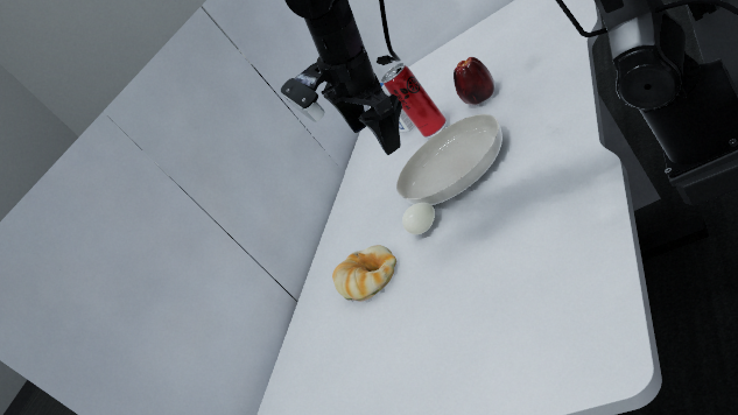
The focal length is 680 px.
The yellow orange bread at column 358, row 282: how wide in m? No need to be exact.
about 0.1 m
Check whether the width of the dark red fruit at column 480, row 81 is under 0.06 m. Yes or no?
no
How far away from the viewer does the yellow orange bread at column 358, row 282 sit in m? No need to be exact.
about 1.1 m
Can you tell how far the dark red fruit at column 480, row 81 is from the camera in m? No need to be exact.
about 1.3 m
Range to the egg at column 417, row 223 in m? No need to be exact.
about 1.1 m
